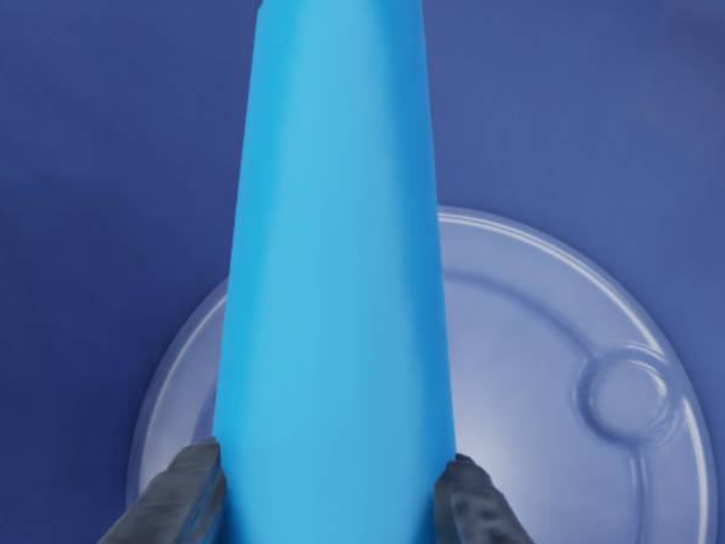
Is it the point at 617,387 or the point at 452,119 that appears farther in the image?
the point at 617,387

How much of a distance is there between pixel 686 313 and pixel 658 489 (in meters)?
0.057

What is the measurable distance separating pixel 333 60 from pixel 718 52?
14.2cm

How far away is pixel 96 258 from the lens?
0.403 m

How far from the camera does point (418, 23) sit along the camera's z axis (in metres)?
0.198

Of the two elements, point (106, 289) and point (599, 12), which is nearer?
point (599, 12)

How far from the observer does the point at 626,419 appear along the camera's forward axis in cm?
44.6

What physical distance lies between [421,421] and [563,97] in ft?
0.800

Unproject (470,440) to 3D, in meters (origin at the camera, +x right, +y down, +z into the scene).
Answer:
(0.034, 0.053, 0.445)

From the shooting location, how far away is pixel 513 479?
17.34 inches

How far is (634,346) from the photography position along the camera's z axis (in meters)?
0.448

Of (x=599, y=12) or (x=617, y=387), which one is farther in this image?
(x=617, y=387)

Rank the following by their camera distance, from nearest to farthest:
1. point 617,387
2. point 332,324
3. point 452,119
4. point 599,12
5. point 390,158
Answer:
1. point 332,324
2. point 390,158
3. point 599,12
4. point 452,119
5. point 617,387

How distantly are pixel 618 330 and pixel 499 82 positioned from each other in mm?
112

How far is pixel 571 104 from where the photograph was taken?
0.367 m

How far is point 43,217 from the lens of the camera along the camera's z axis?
14.57 inches

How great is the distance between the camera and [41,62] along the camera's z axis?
1.066 feet

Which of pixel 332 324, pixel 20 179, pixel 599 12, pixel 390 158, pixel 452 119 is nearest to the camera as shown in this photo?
pixel 332 324

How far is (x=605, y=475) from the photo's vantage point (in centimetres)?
43.8

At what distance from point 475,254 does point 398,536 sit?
0.343 metres

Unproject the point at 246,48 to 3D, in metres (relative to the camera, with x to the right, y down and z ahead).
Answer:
(-0.030, -0.057, 0.360)

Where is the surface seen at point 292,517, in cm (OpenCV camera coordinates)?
(-0.6, 2.1, 12.0)

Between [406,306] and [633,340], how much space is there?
0.314 m
